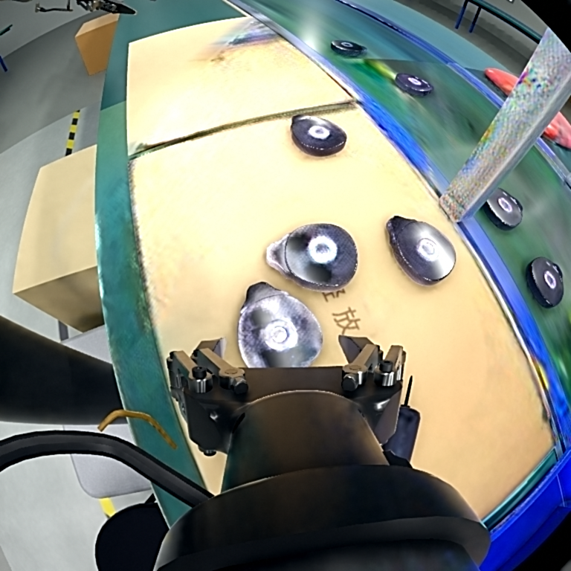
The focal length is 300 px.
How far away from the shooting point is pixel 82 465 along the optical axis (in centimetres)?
57.0

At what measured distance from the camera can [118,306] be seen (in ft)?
0.863

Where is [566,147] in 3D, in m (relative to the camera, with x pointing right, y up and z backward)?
(0.759, 0.372, -0.481)

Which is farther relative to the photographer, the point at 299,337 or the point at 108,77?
the point at 108,77

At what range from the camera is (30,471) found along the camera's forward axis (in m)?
0.718

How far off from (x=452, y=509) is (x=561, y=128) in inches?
36.11

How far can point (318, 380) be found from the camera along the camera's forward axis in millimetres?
124

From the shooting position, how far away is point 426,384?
0.800ft

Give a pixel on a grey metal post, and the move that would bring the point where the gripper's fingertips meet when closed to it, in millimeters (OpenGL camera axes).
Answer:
(528, 100), offset (210, 199, 73)

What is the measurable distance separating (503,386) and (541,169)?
0.474 metres

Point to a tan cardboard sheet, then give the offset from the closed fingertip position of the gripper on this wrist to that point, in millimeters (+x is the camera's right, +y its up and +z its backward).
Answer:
(252, 67), offset (-59, 449, -219)

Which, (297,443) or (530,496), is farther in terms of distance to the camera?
(530,496)

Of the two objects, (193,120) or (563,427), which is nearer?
(563,427)

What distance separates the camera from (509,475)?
0.203 meters

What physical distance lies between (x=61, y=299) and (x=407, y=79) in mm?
1003

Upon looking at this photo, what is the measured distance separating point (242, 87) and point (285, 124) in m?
0.133

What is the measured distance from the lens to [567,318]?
0.281 meters

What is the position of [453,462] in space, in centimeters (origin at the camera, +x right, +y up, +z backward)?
(15.7, -16.6, -21.4)

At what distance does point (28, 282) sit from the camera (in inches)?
22.59
